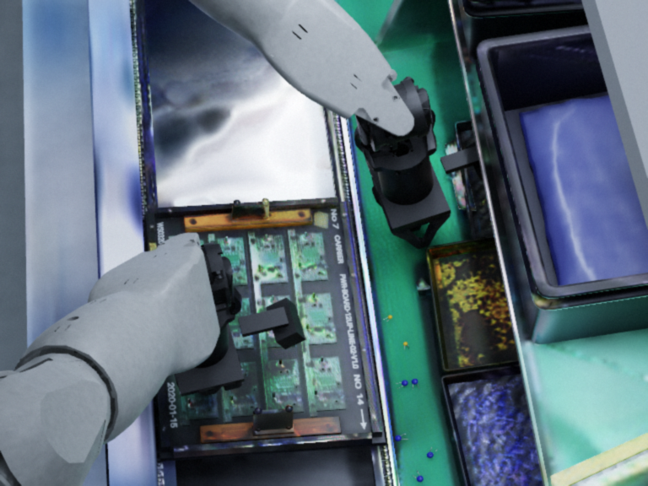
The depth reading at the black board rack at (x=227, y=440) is 2.01 m.
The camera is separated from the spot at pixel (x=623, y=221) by 1.89 m.
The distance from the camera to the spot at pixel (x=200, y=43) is 2.51 m.
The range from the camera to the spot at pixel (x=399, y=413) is 2.05 m.
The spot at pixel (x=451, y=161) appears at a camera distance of 2.08 m.
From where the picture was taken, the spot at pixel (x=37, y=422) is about 1.42 m away.
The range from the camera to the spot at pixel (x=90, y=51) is 2.34 m.
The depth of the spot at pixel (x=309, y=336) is 2.10 m.
